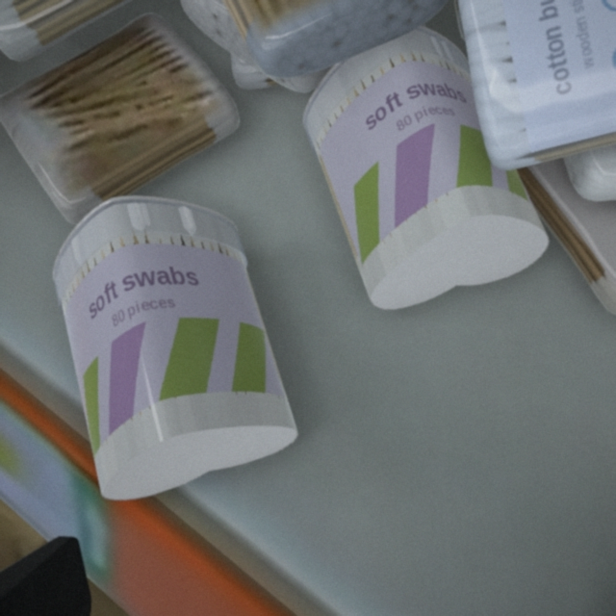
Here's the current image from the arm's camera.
**Does the heart swab container at (172, 295) sit beyond the 10 cm mark from the camera? Return a boolean.**
True

**Which of these is closer to the viewer: point (571, 77) or point (124, 70)?**
point (571, 77)

**Let me know the depth of point (291, 10). (in cm)**
21.1

